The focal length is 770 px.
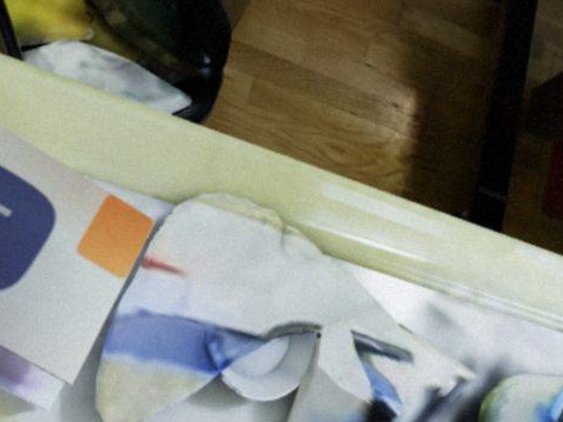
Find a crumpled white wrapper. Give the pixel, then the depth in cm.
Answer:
(251,271), 44.9 cm

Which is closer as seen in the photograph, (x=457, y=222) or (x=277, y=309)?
(x=277, y=309)

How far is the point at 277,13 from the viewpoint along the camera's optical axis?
4.987 ft

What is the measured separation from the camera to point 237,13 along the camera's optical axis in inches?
47.72

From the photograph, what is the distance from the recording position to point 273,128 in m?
1.464

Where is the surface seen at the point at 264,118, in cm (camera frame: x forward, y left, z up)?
(146.3, 3.1, 17.4)

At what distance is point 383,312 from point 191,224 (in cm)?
13.1

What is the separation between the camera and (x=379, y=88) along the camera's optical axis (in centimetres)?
155.5

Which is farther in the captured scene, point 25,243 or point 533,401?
point 533,401

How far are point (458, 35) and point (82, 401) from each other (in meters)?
1.395

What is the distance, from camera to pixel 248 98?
1462mm

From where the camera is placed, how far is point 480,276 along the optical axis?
51.8 centimetres

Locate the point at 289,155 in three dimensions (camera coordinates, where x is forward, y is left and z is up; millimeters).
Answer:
(1463, -16, 105)

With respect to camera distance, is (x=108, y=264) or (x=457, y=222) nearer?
(x=108, y=264)

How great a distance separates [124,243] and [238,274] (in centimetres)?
13.8

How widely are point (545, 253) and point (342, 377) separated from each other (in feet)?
0.675

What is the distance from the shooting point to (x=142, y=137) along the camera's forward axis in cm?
46.7

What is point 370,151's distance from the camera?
1.518 metres
